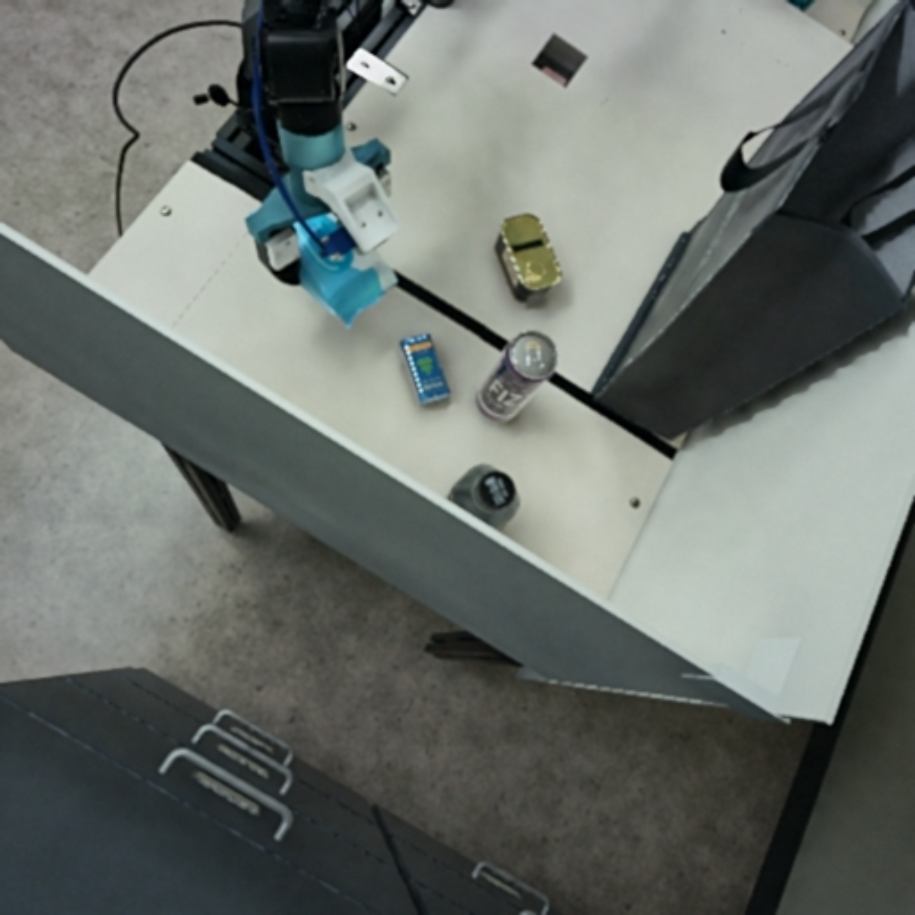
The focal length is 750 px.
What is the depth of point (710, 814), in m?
1.660
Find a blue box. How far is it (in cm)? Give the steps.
Pixel: (420, 370)
Opposite edges: (414, 338), (435, 402)
Span in the image = √((435 − 414)² + (402 − 338)²) = 67 px
True span ≈ 8.1 cm
Distance from the camera = focal length × true span / span in the image = 750 × 8.1 / 67 = 90.7 cm
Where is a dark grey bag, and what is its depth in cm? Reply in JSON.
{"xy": [774, 301], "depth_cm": 67.5}
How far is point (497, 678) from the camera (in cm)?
163.7
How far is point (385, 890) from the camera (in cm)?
84.2
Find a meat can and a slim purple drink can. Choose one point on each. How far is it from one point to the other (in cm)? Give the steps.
Meat can: pixel (522, 276), depth ≈ 92.0 cm
Slim purple drink can: pixel (494, 402), depth ≈ 86.2 cm
Difference in the image plane ≈ 16.4 cm
Depth difference = 92.0 − 86.2 = 5.8 cm
Straight-line distance = √(difference in the image plane² + depth difference²) = √(16.4² + 5.8²) = 17.4 cm
